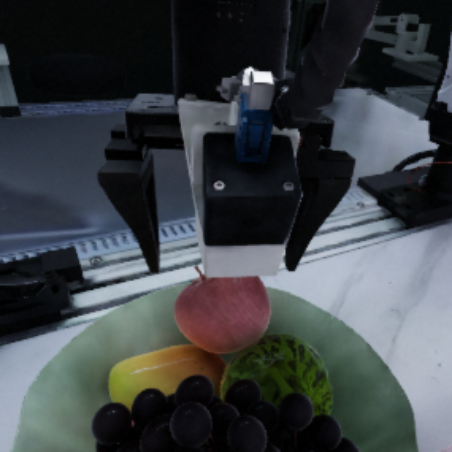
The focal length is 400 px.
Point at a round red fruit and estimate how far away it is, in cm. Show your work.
Pixel: (221, 319)
Opposite edges: (174, 303), (269, 320)
Apparent size = √((269 − 174)² + (320 − 303)²) = 97 px
Physical size ≈ 6.3 cm
Distance from the camera = focal length × physical size ÷ apparent size = 400 × 6.3 ÷ 97 = 26.0 cm
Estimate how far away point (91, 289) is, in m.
0.39
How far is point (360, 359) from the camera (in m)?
0.27
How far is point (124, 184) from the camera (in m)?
0.20
